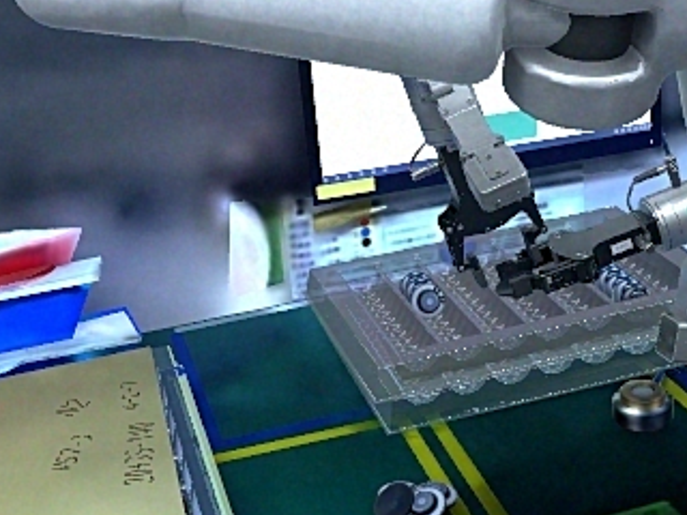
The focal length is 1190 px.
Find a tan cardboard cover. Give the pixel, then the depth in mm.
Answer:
(91, 494), 1002 mm

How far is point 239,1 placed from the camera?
701 millimetres

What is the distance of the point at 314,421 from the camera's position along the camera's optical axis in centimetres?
123.4

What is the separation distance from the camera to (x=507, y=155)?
946mm

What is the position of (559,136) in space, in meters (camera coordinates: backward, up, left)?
(-1.488, 0.152, -0.271)

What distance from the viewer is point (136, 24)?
707 mm

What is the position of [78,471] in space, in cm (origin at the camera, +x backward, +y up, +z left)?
(-103.7, -18.4, 22.9)

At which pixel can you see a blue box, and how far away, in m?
(61, 312), 1.311 m

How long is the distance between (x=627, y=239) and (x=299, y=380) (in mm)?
404

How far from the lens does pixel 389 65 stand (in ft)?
2.336

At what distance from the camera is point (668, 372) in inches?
49.42

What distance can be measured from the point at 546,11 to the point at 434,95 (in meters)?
0.301

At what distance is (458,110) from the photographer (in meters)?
0.987

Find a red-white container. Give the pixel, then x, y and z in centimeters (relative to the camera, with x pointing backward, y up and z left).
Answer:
(22,254), at (-132.6, 0.4, 35.6)

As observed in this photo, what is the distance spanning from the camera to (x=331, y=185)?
1426mm

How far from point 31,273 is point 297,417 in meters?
0.338
